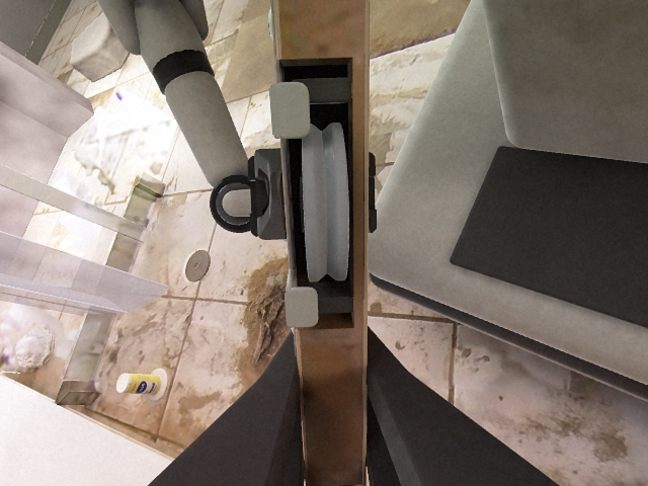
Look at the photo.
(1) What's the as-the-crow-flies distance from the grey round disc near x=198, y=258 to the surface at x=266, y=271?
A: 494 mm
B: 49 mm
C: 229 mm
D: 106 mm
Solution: C: 229 mm
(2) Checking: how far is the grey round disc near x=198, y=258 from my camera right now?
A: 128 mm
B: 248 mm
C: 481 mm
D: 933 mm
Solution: D: 933 mm
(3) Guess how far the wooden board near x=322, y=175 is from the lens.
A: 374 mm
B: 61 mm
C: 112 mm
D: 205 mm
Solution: B: 61 mm
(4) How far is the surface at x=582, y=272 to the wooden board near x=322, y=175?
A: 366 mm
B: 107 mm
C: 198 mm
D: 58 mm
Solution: A: 366 mm
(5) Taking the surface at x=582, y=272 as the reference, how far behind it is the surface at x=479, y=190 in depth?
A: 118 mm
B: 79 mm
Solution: B: 79 mm
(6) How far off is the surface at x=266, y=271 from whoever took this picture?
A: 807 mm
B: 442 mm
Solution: A: 807 mm
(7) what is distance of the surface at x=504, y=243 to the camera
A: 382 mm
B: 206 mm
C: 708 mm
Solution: A: 382 mm
